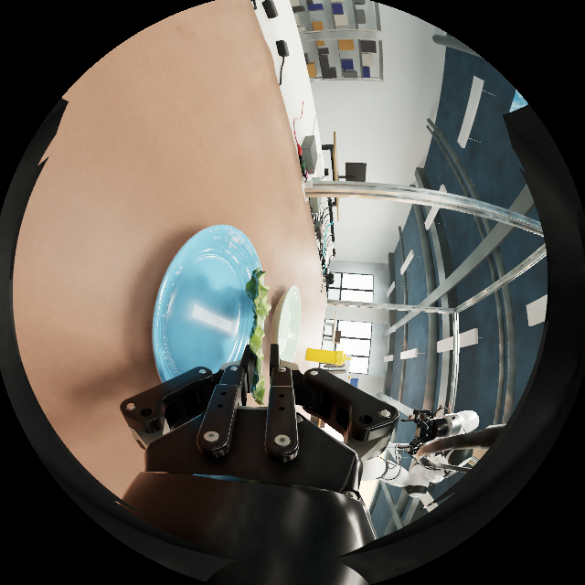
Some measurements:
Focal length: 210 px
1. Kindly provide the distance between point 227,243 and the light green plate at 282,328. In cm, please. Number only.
31.3
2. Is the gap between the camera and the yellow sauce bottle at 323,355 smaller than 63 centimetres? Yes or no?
no
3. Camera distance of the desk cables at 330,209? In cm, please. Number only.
118.5
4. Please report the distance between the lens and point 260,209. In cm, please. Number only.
32.1
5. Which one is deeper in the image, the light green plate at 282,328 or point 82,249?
light green plate at 282,328
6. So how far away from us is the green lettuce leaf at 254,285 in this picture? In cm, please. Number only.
20.4
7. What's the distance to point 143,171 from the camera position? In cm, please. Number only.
10.6
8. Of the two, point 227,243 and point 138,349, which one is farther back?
point 227,243
